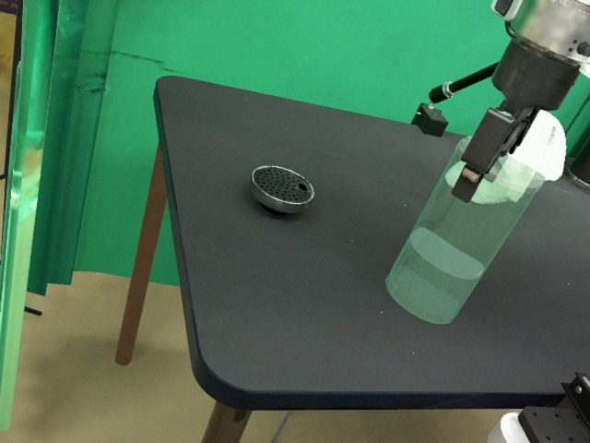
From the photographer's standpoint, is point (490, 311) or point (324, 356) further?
point (490, 311)

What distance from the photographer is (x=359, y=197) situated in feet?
3.116

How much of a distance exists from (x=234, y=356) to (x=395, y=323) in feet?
0.720

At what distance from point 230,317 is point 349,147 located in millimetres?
531

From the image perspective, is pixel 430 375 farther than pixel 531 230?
No

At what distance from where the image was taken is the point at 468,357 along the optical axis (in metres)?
0.717

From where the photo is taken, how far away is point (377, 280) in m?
0.784

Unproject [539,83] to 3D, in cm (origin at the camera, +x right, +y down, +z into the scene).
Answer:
(23.5, -13.2, 58.4)

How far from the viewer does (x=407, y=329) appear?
28.40 inches

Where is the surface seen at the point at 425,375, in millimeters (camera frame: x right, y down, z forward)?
(143, 169, 668)

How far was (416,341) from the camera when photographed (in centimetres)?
71.0

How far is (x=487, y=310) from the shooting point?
31.90 inches

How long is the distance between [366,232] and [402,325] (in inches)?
7.22

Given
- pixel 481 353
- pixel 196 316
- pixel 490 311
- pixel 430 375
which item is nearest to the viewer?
pixel 196 316

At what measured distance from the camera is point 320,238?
0.819m

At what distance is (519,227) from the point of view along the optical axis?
105.0cm

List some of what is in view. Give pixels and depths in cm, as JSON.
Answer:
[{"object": "round perforated disc", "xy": [281, 189], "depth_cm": 81.9}]

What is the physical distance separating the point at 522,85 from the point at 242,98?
612 millimetres
